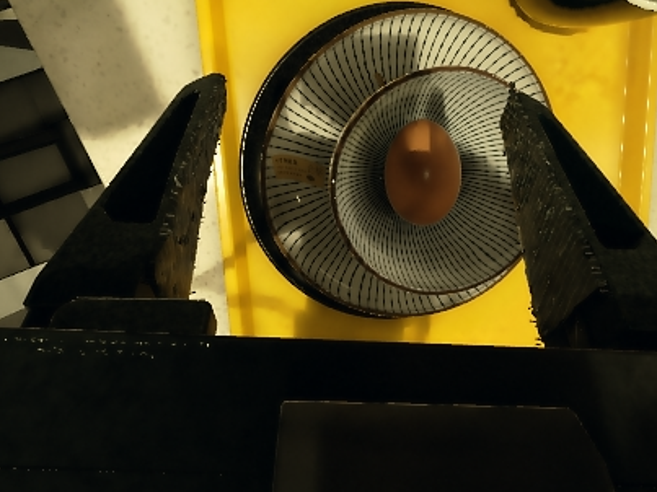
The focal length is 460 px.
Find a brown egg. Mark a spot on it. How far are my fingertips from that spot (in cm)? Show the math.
Where the fingertips would meet: pixel (365, 110), depth ≈ 12.1 cm
Brown egg: pixel (408, 178), depth ≈ 24.4 cm
Ahead = object depth − fingertip depth = 24.4 − 12.1 = 12.3 cm
Right of the fingertips ≈ 3.2 cm
Down from the fingertips ≈ 0.9 cm
Straight-line distance = √(ahead² + right² + down²) = √(12.3² + 3.2² + 0.9²) = 12.7 cm
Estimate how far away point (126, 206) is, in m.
0.088
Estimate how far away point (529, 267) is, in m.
0.098
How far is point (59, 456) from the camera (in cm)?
4.4
